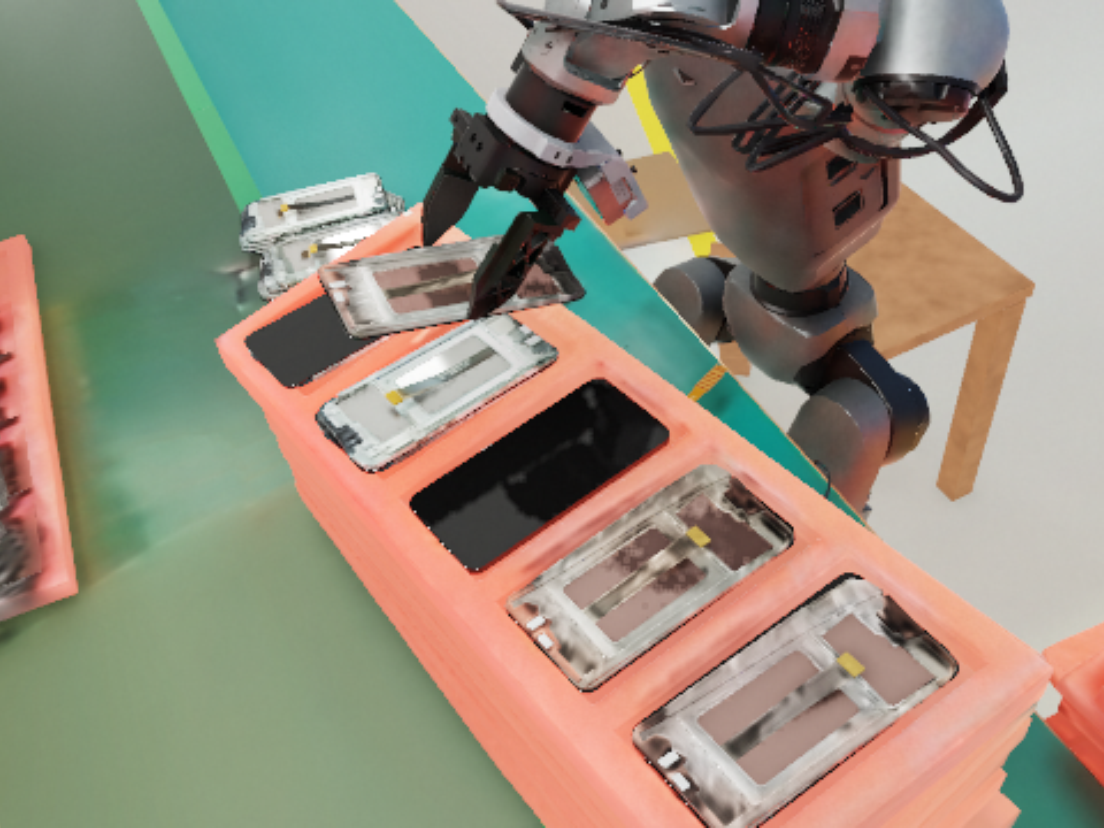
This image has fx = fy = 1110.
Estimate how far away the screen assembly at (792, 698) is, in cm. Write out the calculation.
True span ≈ 7.4 cm
Edges: (751, 644), (841, 764)
Span in pixels = √((841 − 751)² + (764 − 644)²) = 150 px
Distance from the camera = focal length × true span / span in pixels = 1110 × 7.4 / 150 = 54.8 cm
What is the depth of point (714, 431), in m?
0.675
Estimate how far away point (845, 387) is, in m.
1.074
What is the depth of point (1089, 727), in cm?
76.9
